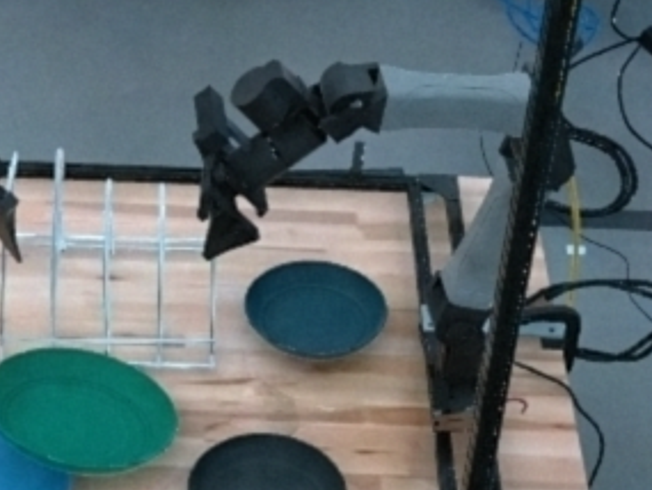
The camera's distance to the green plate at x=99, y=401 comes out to 8 feet.
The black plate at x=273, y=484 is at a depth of 8 feet.
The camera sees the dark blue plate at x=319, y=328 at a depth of 8 feet.
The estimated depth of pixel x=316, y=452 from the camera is 8 feet.
